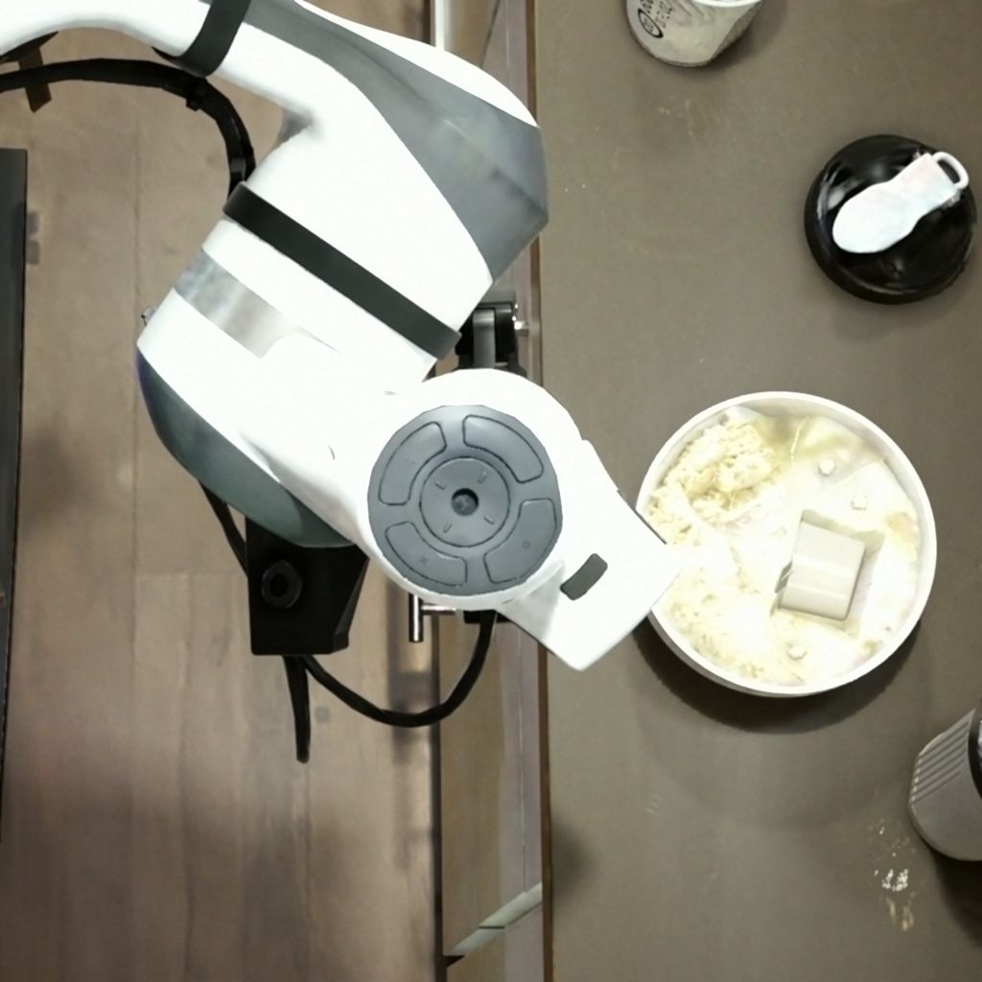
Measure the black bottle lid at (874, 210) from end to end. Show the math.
Actual size ≈ 9.8 cm
Edge pixels: (813, 180), (967, 257)
Apparent size = √((967 - 813)² + (257 - 180)²) = 172 px
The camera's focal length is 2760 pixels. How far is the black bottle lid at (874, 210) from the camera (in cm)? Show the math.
Distance from the camera = focal length × actual size / apparent size = 2760 × 9.8 / 172 = 157.3 cm
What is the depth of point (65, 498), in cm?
244.9
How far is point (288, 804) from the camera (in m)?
2.409
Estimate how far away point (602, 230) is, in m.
1.570
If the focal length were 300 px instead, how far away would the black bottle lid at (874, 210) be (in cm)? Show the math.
Distance from the camera = focal length × actual size / apparent size = 300 × 9.8 / 172 = 17.1 cm
